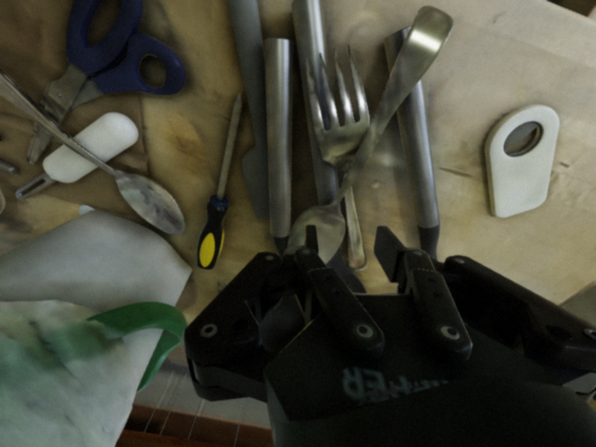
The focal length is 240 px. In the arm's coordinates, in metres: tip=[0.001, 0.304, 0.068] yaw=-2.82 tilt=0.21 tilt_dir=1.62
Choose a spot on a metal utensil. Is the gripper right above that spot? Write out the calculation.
Metal utensil: at (423, 47)
Where the gripper would land: (338, 199)
Offset right in the image ~ 0.037 m
Offset up in the image ~ 0.111 m
Image right, in the arm's axes = (cos(yaw), sin(yaw)) = (cos(-2.82), sin(-2.82)) = (-0.949, -0.316)
Image up, in the arm's axes = (-sin(yaw), cos(yaw)) = (0.316, -0.949)
Move = offset right * image right + offset up * image up = 0.037 * (-0.949, -0.316) + 0.111 * (0.316, -0.949) = (0.000, -0.117) m
New position = tip + move = (0.001, 0.304) + (0.000, -0.117) = (0.001, 0.187) m
Length of the move = sqrt(0.000**2 + (-0.117)**2) = 0.117 m
Lined up (within 0.02 m)? 0.117 >= 0.02, so no
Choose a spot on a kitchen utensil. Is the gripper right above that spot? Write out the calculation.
Kitchen utensil: at (282, 193)
Where the gripper would land: (338, 199)
Offset right in the image ~ -0.052 m
Offset up in the image ~ 0.007 m
Image right, in the arm's axes = (cos(yaw), sin(yaw)) = (cos(-2.82), sin(-2.82)) = (-0.949, -0.316)
Image up, in the arm's axes = (-sin(yaw), cos(yaw)) = (0.316, -0.949)
Move = offset right * image right + offset up * image up = -0.052 * (-0.949, -0.316) + 0.007 * (0.316, -0.949) = (0.052, 0.010) m
New position = tip + move = (0.001, 0.304) + (0.052, 0.010) = (0.053, 0.314) m
Length of the move = sqrt(0.052**2 + 0.010**2) = 0.053 m
Lined up (within 0.02 m)? 0.053 >= 0.02, so no
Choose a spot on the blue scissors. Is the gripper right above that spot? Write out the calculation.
Blue scissors: at (109, 53)
Where the gripper would land: (338, 199)
Offset right in the image ~ -0.182 m
Offset up in the image ~ 0.107 m
Image right, in the arm's axes = (cos(yaw), sin(yaw)) = (cos(-2.82), sin(-2.82)) = (-0.949, -0.316)
Image up, in the arm's axes = (-sin(yaw), cos(yaw)) = (0.316, -0.949)
Move = offset right * image right + offset up * image up = -0.182 * (-0.949, -0.316) + 0.107 * (0.316, -0.949) = (0.207, -0.044) m
New position = tip + move = (0.001, 0.304) + (0.207, -0.044) = (0.208, 0.260) m
Length of the move = sqrt(0.207**2 + (-0.044)**2) = 0.212 m
Lined up (within 0.02 m)? 0.212 >= 0.02, so no
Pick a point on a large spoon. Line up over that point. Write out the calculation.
Large spoon: at (410, 122)
Where the gripper would land: (338, 199)
Offset right in the image ~ 0.046 m
Offset up in the image ~ 0.067 m
Image right, in the arm's axes = (cos(yaw), sin(yaw)) = (cos(-2.82), sin(-2.82)) = (-0.949, -0.316)
Image up, in the arm's axes = (-sin(yaw), cos(yaw)) = (0.316, -0.949)
Move = offset right * image right + offset up * image up = 0.046 * (-0.949, -0.316) + 0.067 * (0.316, -0.949) = (-0.022, -0.078) m
New position = tip + move = (0.001, 0.304) + (-0.022, -0.078) = (-0.021, 0.226) m
Length of the move = sqrt((-0.022)**2 + (-0.078)**2) = 0.081 m
Lined up before the move (within 0.02 m)? 0.081 >= 0.02, so no
